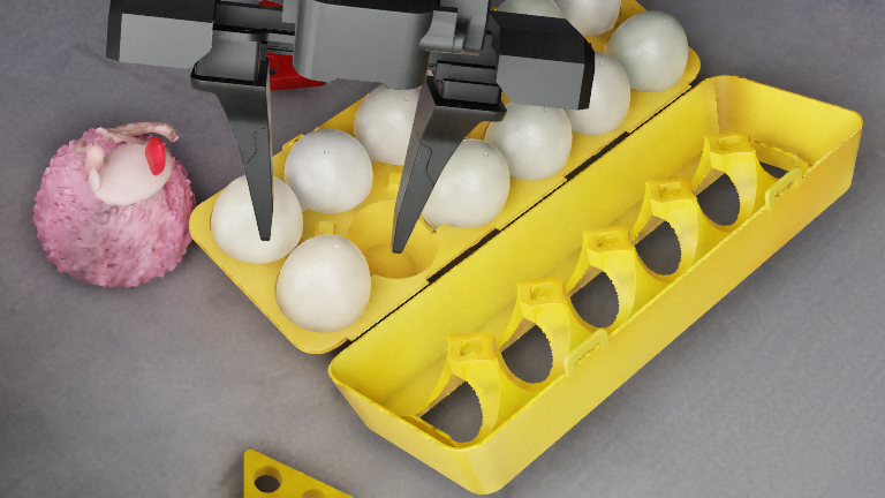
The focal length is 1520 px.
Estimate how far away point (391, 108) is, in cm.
69.2
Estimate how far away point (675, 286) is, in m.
0.643
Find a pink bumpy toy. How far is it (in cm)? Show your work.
Location: (92, 221)
Endpoints: (96, 129), (131, 285)
Span in pixels = sqrt((131 - 96)**2 + (285 - 129)**2) = 160 px
True span ~ 7.2 cm
Depth = focal length * true span / span in pixels = 1520 * 7.2 / 160 = 68.4 cm
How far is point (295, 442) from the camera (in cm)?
65.8
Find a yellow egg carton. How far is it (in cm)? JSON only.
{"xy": [398, 384], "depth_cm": 67.5}
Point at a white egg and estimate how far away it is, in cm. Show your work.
Location: (658, 59)
Endpoints: (628, 19), (676, 83)
Span in pixels = sqrt((676 - 628)**2 + (83 - 19)**2) = 80 px
True span ~ 4.0 cm
Depth = focal length * true span / span in pixels = 1520 * 4.0 / 80 = 76.0 cm
